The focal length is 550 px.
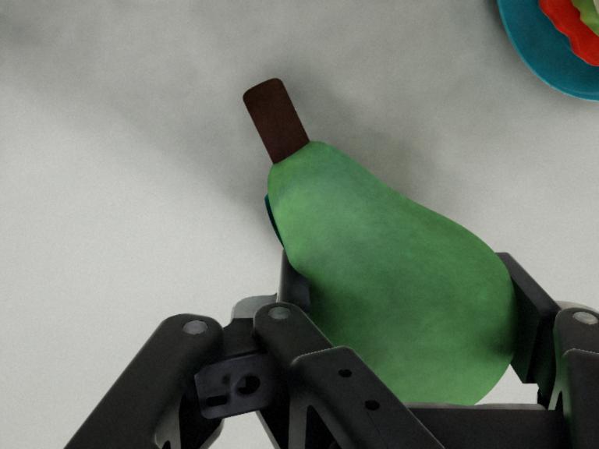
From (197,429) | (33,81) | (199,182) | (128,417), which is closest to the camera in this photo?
(128,417)

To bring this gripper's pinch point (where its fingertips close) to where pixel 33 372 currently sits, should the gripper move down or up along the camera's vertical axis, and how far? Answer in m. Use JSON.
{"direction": "down", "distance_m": 0.037}

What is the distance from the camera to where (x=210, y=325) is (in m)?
0.12

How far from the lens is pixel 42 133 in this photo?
0.529 ft

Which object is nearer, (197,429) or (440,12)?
(197,429)

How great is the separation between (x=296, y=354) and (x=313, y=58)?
97 mm

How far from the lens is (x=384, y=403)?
3.49 inches

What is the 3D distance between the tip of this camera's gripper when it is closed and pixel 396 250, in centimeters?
3.8

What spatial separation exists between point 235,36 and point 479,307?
10.1cm

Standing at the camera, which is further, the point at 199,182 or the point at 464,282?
the point at 199,182

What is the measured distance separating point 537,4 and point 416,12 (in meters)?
0.04

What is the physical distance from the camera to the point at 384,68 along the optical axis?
17.4cm

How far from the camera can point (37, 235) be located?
0.570ft

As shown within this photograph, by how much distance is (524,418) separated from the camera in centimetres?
9.7

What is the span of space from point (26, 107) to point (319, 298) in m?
0.10

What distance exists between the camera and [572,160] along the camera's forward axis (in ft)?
0.66

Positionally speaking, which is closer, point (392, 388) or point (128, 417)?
point (128, 417)

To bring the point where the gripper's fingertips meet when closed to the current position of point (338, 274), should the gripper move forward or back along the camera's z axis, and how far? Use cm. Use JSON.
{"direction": "back", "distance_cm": 3.5}

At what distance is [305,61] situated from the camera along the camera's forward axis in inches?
6.59

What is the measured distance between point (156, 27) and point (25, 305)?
10.1 centimetres

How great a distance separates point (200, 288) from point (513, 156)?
0.398 feet

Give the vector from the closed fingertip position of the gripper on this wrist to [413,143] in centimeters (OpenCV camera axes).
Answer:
(1.0, -4.3, 1.3)

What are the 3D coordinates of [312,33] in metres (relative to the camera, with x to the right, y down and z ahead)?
(0.004, -0.057, 0.164)

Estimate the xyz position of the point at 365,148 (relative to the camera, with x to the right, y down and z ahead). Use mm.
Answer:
(22, -25, 184)

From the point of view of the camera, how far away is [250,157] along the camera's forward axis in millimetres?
177

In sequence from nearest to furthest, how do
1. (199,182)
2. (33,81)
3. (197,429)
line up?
(197,429) → (33,81) → (199,182)

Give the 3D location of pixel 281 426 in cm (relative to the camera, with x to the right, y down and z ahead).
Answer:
(-0.4, 4.5, 12.1)
